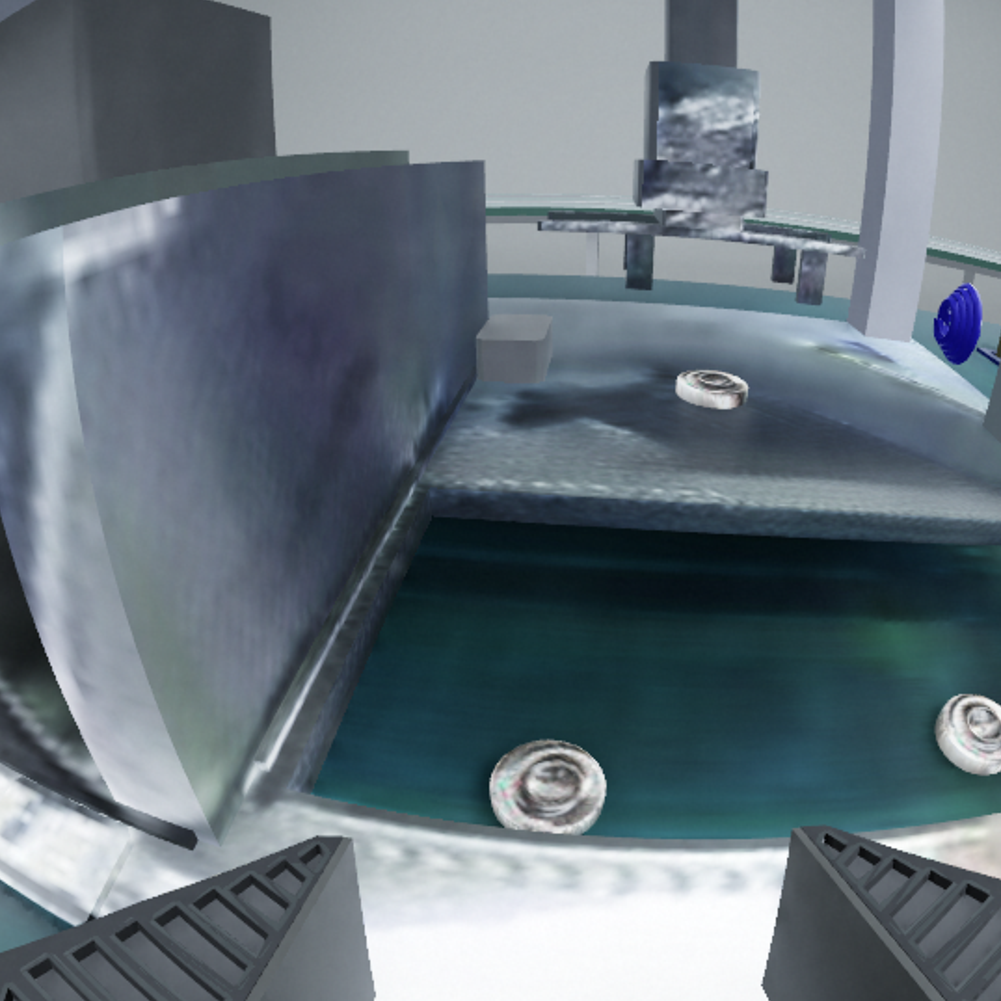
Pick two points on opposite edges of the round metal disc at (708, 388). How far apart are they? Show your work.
True size: about 3.4 cm
Opposite edges: (677, 384), (747, 393)
Apparent size = sqrt((747 - 677)^2 + (393 - 384)^2) = 71 px
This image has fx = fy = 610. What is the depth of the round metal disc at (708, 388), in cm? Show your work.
Depth = focal length * true size / apparent size = 610 * 3.4 / 71 = 29.2 cm
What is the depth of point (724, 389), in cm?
27.5
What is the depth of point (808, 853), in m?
0.06
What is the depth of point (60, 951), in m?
0.03
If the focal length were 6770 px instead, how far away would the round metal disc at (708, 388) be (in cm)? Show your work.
Depth = focal length * true size / apparent size = 6770 * 3.4 / 71 = 324.2 cm
